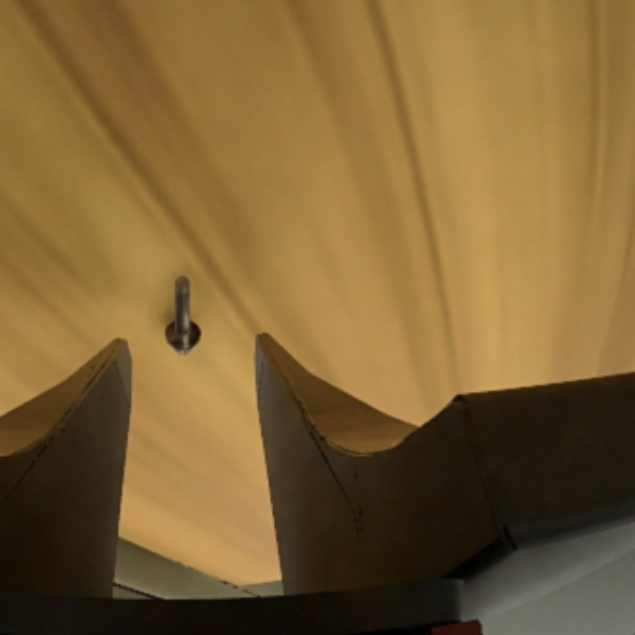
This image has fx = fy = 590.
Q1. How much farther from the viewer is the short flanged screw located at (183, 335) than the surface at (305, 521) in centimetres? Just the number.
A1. 6.9

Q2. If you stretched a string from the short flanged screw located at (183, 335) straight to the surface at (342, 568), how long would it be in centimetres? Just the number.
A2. 10.4

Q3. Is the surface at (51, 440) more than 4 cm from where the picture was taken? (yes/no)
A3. Yes.

